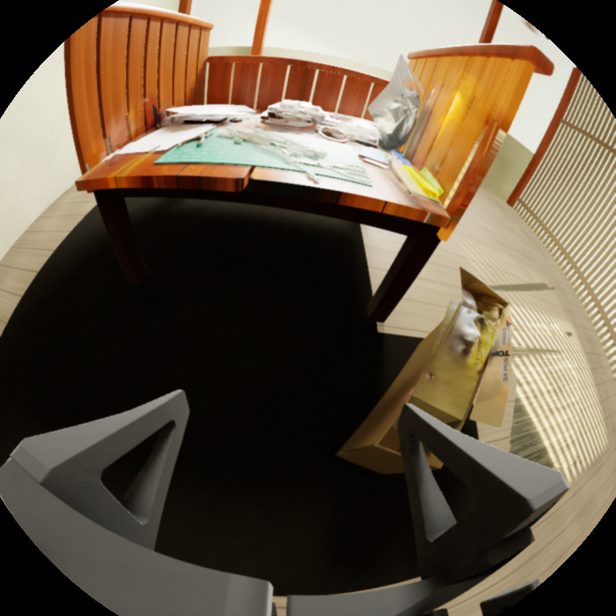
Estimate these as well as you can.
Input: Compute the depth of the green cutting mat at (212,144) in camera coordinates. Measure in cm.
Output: ~46.6 centimeters
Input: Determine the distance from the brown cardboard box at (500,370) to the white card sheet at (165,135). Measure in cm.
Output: ~104.2 centimeters
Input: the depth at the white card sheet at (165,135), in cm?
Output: ~49.6 centimeters
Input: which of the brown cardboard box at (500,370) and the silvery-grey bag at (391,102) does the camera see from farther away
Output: the silvery-grey bag
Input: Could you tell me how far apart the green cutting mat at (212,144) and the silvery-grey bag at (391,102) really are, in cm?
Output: ~61.4 centimeters
